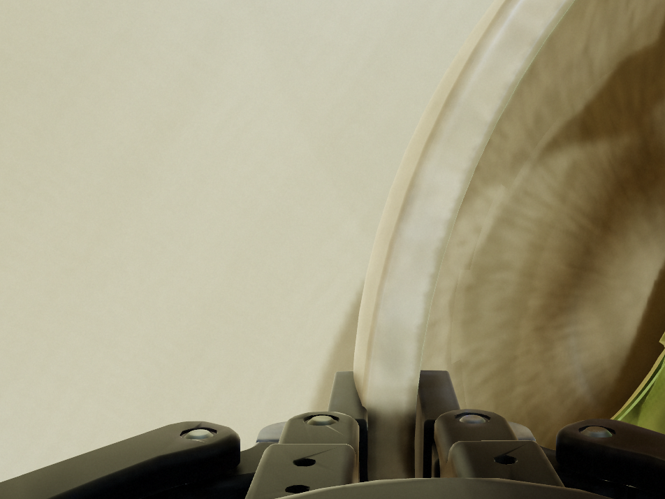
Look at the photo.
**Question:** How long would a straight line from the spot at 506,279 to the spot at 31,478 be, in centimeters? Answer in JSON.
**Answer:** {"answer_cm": 17.0}

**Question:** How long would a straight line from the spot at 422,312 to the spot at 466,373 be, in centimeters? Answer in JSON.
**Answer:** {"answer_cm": 10.0}

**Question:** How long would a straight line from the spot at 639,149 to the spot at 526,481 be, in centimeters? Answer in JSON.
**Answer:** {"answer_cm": 19.5}

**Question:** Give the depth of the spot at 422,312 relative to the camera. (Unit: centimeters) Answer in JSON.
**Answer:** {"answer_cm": 15.0}

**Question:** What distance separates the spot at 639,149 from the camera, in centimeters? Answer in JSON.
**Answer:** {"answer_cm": 26.8}

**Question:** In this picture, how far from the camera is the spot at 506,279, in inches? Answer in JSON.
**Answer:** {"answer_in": 10.1}

